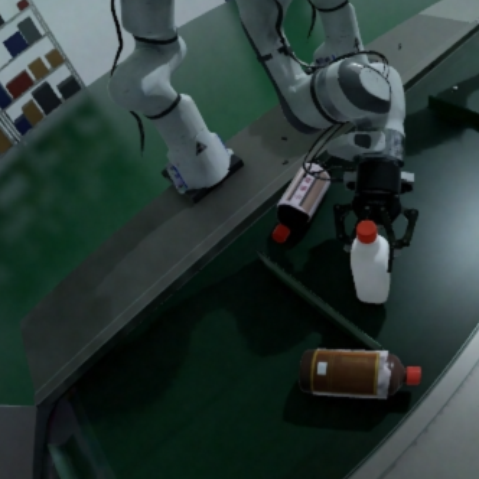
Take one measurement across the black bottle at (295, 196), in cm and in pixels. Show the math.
Physical size ≈ 7.2 cm
Opposite edges: (285, 191), (315, 208)
Size in the image = sqrt((315 - 285)^2 + (208 - 191)^2) = 34 px
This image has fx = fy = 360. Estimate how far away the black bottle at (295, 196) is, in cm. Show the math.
Distance = focal length * physical size / size in the image = 360 * 7.2 / 34 = 76.2 cm
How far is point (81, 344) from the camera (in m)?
0.757
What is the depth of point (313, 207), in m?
0.751
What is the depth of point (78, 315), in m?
0.820
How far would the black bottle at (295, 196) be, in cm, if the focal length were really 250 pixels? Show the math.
Distance = focal length * physical size / size in the image = 250 * 7.2 / 34 = 52.9 cm
